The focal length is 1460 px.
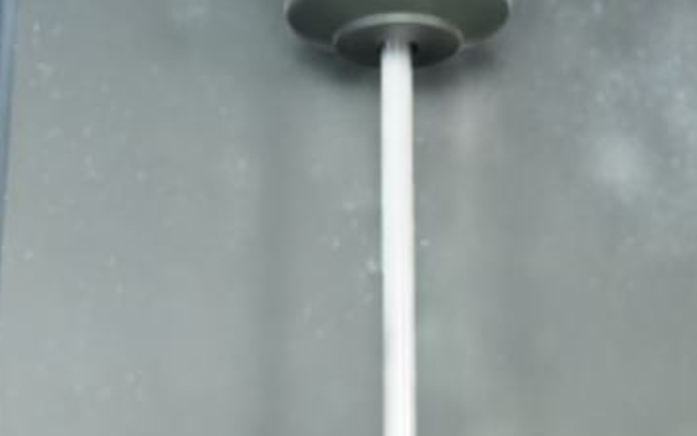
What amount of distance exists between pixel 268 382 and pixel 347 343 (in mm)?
13

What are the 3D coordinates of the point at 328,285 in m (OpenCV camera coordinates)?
(-0.003, 0.010, 0.217)

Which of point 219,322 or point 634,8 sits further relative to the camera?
point 634,8

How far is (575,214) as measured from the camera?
22.4 centimetres

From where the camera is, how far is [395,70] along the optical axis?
204 mm

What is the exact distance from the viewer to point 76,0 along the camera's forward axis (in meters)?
0.226

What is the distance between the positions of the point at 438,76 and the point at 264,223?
0.036m

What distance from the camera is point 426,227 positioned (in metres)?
0.221

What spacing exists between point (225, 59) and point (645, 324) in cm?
7.5

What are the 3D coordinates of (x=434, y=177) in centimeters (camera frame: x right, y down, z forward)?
(1.3, -0.6, 22.3)

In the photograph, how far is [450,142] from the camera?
0.225 m

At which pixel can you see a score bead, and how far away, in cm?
(380,0), 19.8 cm

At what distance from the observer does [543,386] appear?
215 mm

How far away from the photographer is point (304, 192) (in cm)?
22.0

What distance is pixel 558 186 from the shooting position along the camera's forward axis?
0.737 feet
